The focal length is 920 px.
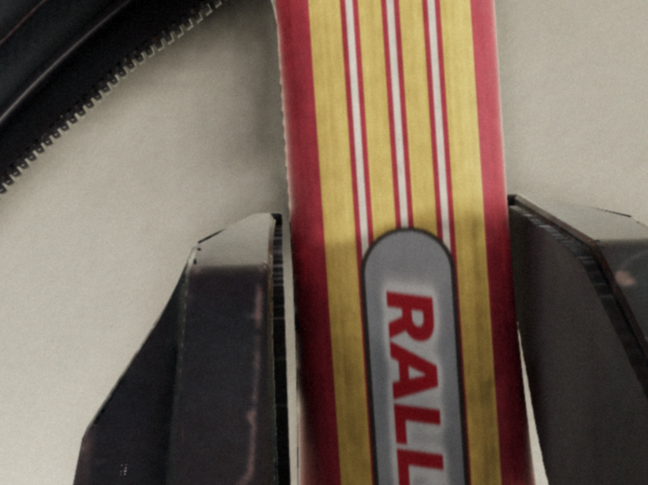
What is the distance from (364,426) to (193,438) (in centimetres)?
3.5

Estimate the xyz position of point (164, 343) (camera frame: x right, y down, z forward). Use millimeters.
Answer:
(-14, 9, 81)

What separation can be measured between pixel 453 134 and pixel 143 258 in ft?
0.188

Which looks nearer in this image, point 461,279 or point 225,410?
point 225,410

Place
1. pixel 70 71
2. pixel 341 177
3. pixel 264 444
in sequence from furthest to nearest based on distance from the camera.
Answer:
1. pixel 70 71
2. pixel 341 177
3. pixel 264 444

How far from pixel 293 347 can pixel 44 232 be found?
0.040 m

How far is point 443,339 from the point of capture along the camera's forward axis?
94 millimetres

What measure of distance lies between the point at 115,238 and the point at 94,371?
0.065 ft

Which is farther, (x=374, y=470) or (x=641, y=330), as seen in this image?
(x=374, y=470)

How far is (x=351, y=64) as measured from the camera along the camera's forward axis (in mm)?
93

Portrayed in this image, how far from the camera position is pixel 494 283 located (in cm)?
9.5

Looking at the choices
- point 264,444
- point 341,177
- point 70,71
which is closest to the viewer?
point 264,444

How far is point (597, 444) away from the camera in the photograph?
0.078 metres

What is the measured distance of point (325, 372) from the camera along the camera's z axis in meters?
0.095

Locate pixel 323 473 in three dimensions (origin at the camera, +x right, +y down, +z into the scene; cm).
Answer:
(0.0, 2.4, 9.5)

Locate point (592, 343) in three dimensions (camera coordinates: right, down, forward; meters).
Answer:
(0.022, 0.008, 0.078)

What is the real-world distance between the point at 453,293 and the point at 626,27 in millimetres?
61

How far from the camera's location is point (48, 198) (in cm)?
13.3

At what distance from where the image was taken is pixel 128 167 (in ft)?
0.435

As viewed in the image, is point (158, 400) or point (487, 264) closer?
point (158, 400)

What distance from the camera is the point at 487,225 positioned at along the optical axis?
0.310 feet

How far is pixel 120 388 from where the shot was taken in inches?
2.99

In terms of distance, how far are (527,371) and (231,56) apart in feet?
0.203
